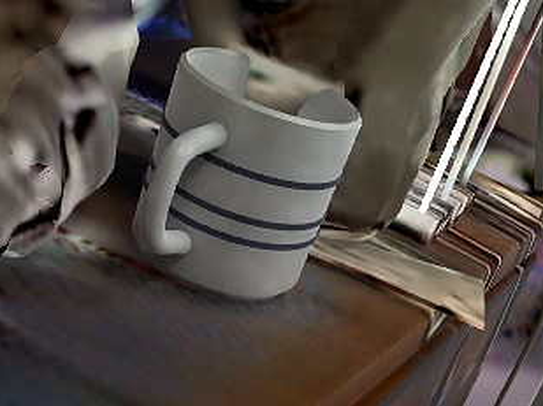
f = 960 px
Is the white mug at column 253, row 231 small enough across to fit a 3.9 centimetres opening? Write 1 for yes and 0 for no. 0
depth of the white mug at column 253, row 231 40.9 centimetres
